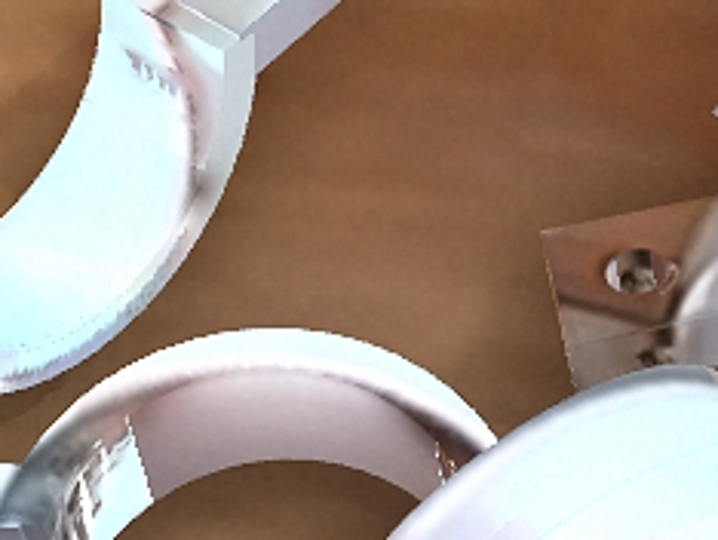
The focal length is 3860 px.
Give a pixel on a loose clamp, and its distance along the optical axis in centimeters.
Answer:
(323, 397), 35.5 centimeters

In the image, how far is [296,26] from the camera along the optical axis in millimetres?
373

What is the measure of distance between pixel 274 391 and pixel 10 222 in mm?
40

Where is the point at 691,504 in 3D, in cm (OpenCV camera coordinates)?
(2.9, 2.0, 33.5)

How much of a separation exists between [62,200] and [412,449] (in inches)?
1.91

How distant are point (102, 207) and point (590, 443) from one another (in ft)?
0.209

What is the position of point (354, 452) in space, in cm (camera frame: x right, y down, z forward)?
(0.0, 1.7, 36.2)

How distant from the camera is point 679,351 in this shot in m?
0.362

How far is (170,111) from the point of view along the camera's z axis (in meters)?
0.375

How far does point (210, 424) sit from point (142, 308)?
2.1 cm

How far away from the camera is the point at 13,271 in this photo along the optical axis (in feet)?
1.231

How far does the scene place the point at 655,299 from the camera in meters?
0.363

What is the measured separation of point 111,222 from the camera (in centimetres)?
37.6

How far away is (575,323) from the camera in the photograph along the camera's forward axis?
36.2 centimetres

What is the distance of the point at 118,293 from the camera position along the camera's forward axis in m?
0.372
